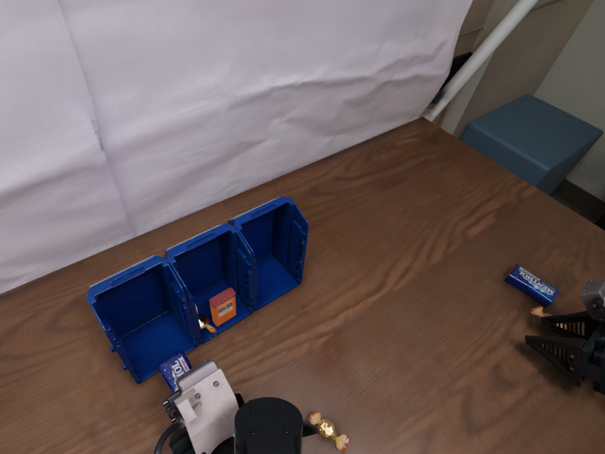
Which is nearer in depth, the blue pack at (524, 281) or the spot at pixel (237, 16)?
The spot at pixel (237, 16) is closer to the camera.

Tell which is farther away: the spot at pixel (472, 86) or the gold wrapped candy at (342, 440).
I'd go with the spot at pixel (472, 86).

Tell me the distance from the viewpoint to the orange candy box at (220, 303). Report lengths in cm. A rough figure will do.
The camera is 53 cm from the orange candy box at (220, 303).

Report the point-to-point distance between the gold wrapped candy at (342, 440) and the blue pack at (524, 281). Report lengths in cm. A rough figure will do.
Roughly 43 cm in a straight line.

whether the spot at pixel (221, 88) is farther from the viewer than the spot at pixel (169, 286)
Return a boolean.
true

Check: the spot at pixel (102, 267) nearer than 98 cm to camera? Return a boolean.
true

